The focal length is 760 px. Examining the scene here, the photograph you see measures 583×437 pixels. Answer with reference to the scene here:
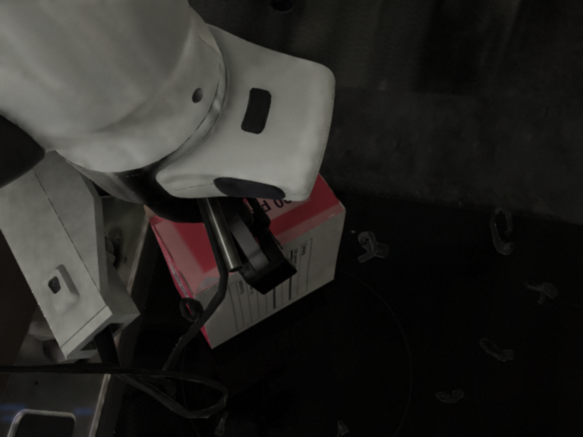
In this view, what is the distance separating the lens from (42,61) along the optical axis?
245 millimetres

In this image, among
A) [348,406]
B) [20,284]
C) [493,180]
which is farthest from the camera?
[20,284]

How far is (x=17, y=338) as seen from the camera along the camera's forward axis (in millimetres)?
1630

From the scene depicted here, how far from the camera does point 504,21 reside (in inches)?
33.01

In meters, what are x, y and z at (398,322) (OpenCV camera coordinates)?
(0.098, 0.095, 0.694)

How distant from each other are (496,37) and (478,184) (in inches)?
7.22

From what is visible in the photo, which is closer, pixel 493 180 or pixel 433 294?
pixel 433 294

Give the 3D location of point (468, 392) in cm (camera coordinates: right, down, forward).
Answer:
(15.6, 15.3, 66.8)

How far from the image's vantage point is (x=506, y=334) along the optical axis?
0.689 m

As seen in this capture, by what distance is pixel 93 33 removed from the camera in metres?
0.245

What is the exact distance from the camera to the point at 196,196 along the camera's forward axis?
14.26 inches

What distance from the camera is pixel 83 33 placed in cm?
24.2

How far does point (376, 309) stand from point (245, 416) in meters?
0.152

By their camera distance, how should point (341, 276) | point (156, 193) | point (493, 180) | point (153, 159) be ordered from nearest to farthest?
point (153, 159) → point (156, 193) → point (341, 276) → point (493, 180)

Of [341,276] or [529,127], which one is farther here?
[529,127]

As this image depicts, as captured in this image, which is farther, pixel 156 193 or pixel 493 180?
pixel 493 180

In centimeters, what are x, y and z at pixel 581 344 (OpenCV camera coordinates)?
(26.3, 11.4, 68.6)

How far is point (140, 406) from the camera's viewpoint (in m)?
0.663

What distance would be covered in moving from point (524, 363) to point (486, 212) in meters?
0.149

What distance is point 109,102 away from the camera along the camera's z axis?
275 mm

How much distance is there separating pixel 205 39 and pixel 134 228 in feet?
1.408

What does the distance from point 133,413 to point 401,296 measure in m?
0.261

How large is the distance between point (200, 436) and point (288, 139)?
1.282 feet
